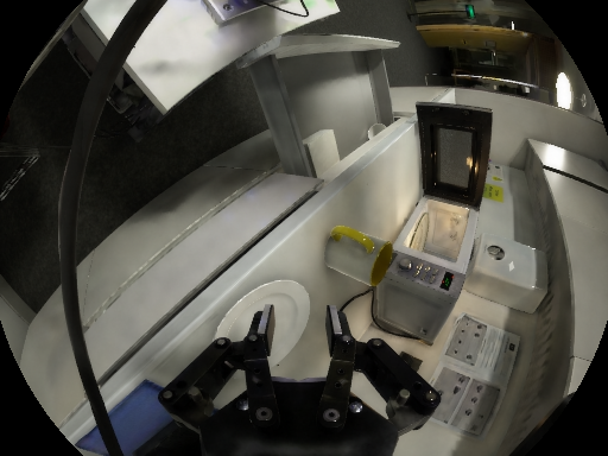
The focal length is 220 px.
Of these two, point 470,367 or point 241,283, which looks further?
point 470,367

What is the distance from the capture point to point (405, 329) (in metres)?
0.629

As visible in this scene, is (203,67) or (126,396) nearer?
(126,396)

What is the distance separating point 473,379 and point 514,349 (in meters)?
0.204

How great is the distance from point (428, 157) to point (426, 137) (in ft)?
0.252

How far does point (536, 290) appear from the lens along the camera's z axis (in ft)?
1.433

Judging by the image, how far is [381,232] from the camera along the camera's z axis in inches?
21.95

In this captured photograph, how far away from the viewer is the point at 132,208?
2.616 ft

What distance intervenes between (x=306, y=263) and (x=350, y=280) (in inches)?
7.48

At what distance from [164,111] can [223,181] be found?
1.135 ft

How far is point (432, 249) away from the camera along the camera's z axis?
0.868 meters

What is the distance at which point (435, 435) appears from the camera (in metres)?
0.348

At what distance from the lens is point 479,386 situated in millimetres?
402

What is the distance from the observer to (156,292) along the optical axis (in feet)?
0.965

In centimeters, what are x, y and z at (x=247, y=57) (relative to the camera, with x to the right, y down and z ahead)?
(-11.1, -33.6, 33.0)

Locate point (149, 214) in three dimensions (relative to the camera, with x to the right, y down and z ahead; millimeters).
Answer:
(-531, -47, 619)

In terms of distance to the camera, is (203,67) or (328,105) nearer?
(203,67)
